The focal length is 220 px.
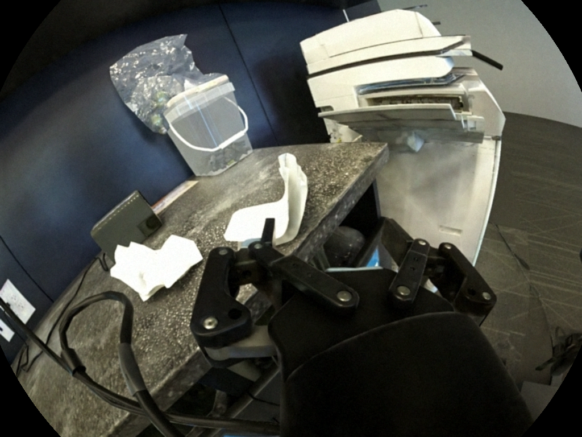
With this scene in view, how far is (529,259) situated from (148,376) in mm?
1599

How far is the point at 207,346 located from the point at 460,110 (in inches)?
31.04

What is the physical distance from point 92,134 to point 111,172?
0.142 m

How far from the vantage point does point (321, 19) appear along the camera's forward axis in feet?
3.278

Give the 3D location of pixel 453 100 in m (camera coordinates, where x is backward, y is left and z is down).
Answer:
(-0.461, -0.490, -0.355)

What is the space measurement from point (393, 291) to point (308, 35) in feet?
4.633

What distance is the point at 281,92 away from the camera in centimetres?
92.9

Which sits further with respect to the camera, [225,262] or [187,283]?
[187,283]

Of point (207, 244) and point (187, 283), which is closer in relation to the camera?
point (187, 283)

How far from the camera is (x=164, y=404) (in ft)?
0.462

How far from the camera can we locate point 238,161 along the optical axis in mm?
614

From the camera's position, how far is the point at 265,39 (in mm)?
789

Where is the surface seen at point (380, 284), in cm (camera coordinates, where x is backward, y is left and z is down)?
(-9.1, -4.1, 3.0)

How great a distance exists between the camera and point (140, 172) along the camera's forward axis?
1.940 ft

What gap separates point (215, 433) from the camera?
21.0cm

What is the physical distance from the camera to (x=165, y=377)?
0.146 m

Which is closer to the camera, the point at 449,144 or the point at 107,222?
the point at 107,222
